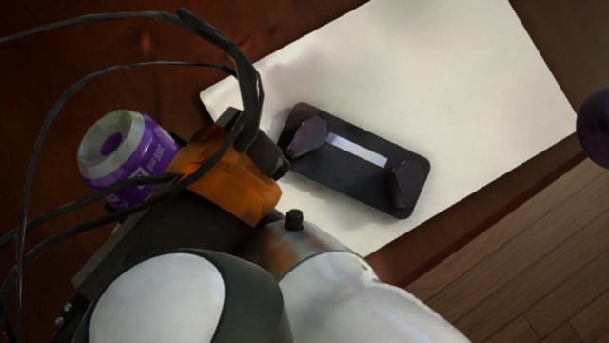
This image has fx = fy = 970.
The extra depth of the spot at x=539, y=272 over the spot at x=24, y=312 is 87.4 cm.
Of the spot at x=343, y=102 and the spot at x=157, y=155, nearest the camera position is the spot at x=157, y=155.
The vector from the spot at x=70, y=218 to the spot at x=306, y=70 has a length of 24.5 cm.
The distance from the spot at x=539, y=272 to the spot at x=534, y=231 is 7.2 cm.
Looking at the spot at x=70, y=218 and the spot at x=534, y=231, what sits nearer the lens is the spot at x=70, y=218.
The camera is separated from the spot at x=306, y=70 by 87.5 cm.
